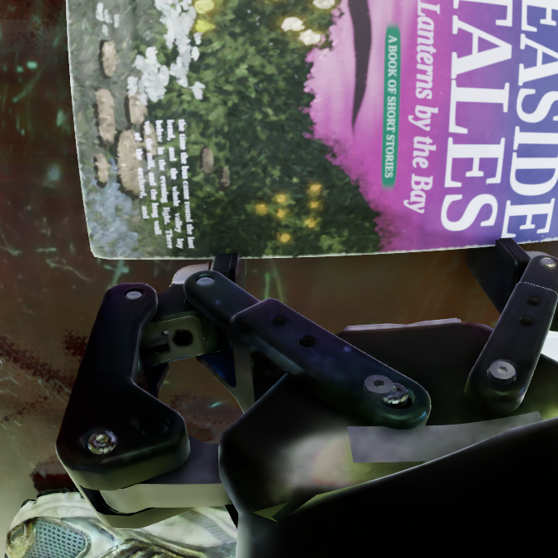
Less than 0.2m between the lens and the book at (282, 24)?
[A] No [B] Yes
B
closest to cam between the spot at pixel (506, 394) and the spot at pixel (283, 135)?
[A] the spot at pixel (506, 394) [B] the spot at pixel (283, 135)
A
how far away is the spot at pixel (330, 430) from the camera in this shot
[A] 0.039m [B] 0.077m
B
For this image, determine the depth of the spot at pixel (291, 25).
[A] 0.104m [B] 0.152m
A
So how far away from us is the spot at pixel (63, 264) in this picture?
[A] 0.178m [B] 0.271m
A
